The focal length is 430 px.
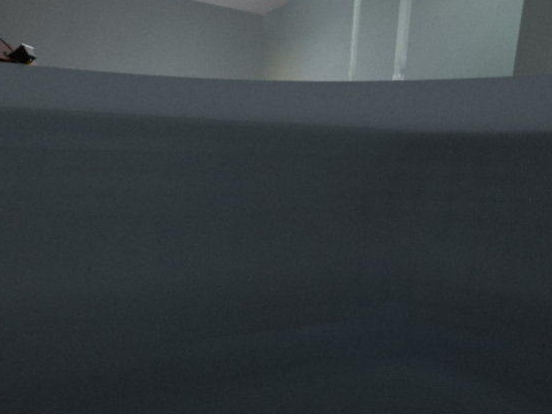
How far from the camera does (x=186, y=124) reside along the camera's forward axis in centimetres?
4.0

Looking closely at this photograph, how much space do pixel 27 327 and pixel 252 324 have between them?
2.4cm

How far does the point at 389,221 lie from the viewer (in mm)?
58

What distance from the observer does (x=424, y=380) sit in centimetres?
4.7

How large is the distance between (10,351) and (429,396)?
43 millimetres

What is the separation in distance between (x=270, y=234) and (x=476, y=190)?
26mm

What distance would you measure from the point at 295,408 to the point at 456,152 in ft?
0.112

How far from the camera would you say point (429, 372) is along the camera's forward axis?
0.161ft

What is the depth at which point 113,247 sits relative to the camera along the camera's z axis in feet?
0.148

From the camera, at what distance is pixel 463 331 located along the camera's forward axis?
0.054 metres

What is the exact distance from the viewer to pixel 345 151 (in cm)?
5.1

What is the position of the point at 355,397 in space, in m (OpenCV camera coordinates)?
(0.008, 0.019, 0.043)

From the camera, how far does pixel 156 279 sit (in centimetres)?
4.7

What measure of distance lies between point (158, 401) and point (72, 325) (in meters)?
0.012

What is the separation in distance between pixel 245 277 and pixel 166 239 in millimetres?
11

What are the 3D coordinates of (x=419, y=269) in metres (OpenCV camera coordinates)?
(0.019, 0.009, 0.059)

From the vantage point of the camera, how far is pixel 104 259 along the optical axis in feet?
0.147

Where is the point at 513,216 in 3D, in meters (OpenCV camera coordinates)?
(0.028, 0.001, 0.053)
